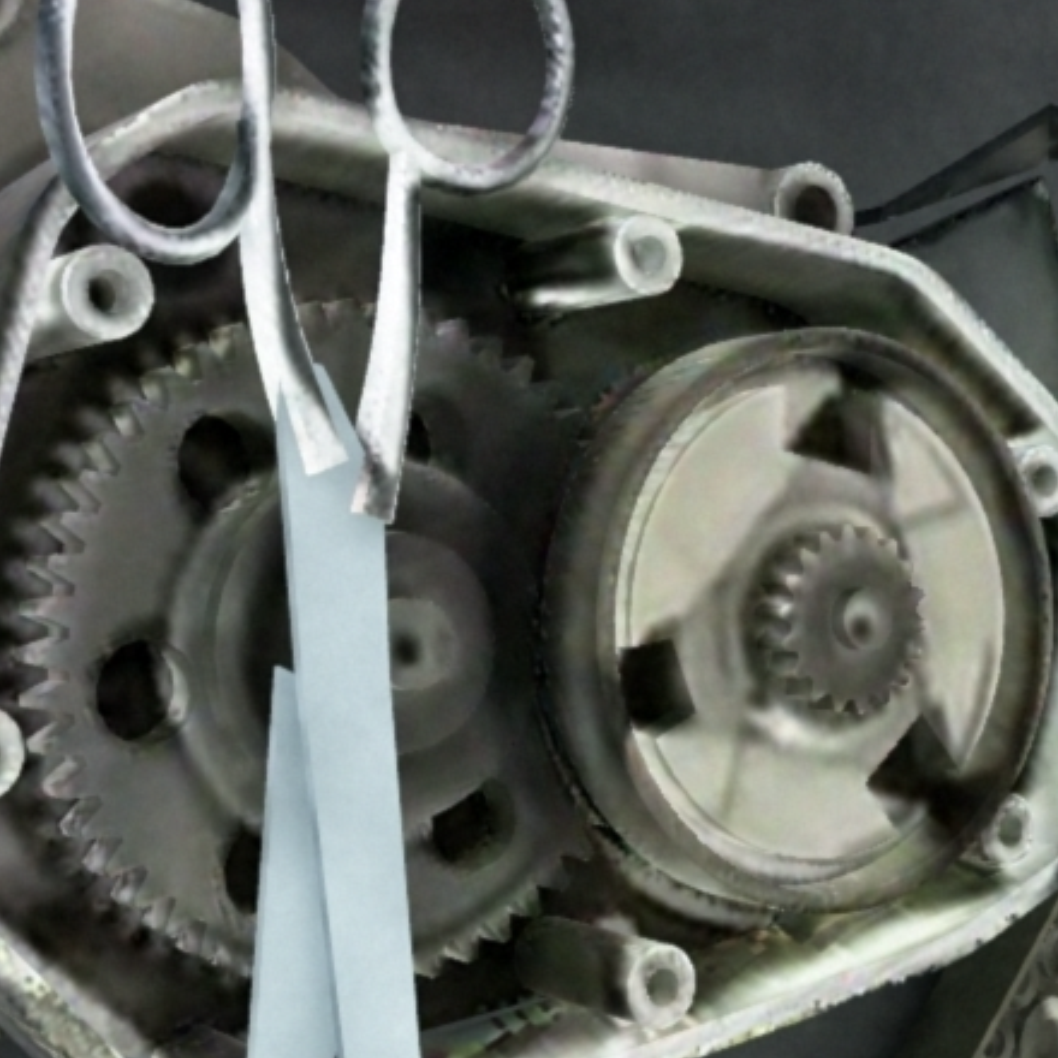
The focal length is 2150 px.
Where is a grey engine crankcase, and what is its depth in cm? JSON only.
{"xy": [708, 537], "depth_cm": 30.0}
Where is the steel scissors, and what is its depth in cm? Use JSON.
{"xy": [330, 811], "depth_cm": 25.8}
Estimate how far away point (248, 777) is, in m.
0.28
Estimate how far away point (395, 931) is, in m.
0.26
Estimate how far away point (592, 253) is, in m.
0.30
